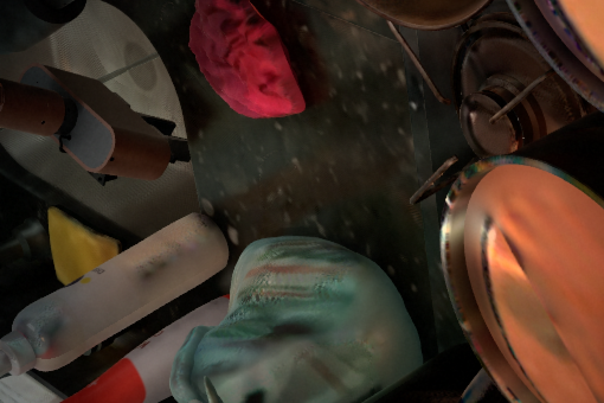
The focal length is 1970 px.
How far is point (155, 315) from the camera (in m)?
2.015
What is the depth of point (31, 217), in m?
2.155
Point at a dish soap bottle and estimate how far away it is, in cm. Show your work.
Position in the image: (172, 256)
Endpoints: (105, 262), (139, 318)
Span in the image = √((139 - 105)² + (318 - 262)²) = 66 px
True span ≈ 6.0 cm
Depth = focal length × true span / span in the image = 1970 × 6.0 / 66 = 179.1 cm
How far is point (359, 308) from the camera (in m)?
1.598
